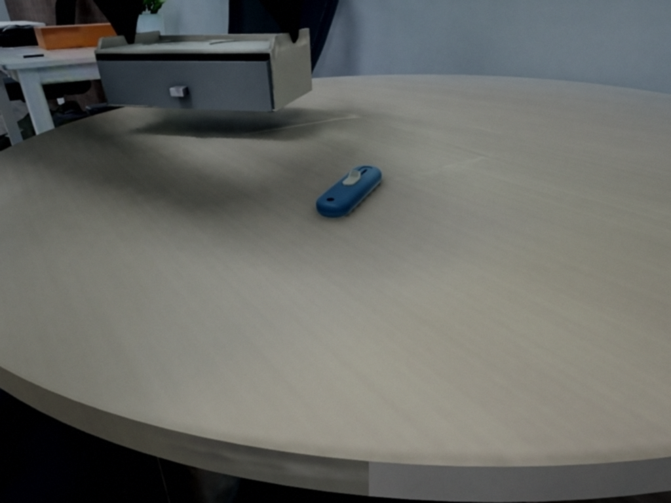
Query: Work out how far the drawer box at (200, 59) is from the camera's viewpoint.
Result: 72 cm
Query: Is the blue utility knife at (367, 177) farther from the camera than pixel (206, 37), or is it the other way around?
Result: pixel (206, 37)
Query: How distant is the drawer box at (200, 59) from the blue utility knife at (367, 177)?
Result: 42 cm
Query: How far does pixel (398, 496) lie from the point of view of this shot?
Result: 20 cm
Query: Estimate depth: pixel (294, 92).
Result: 63 cm
